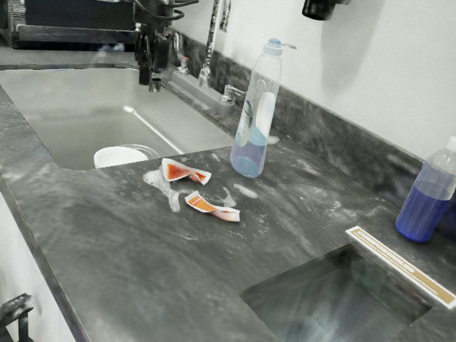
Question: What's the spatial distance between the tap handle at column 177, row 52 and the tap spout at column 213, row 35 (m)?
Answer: 0.185

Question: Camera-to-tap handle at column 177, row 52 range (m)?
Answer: 1.199

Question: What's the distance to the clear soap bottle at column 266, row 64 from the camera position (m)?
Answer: 0.700

